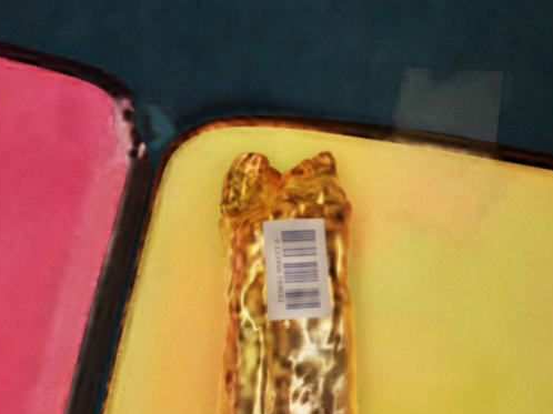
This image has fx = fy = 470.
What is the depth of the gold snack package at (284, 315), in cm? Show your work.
True size ≈ 5.3 cm
Edge pixels: (223, 315), (353, 315)
Size in pixels = 353 − 223 = 130 px
Distance = focal length × true size / size in pixels = 470 × 5.3 / 130 = 19.2 cm
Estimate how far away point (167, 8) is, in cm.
25.9
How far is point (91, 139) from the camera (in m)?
0.243
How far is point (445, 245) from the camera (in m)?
0.230
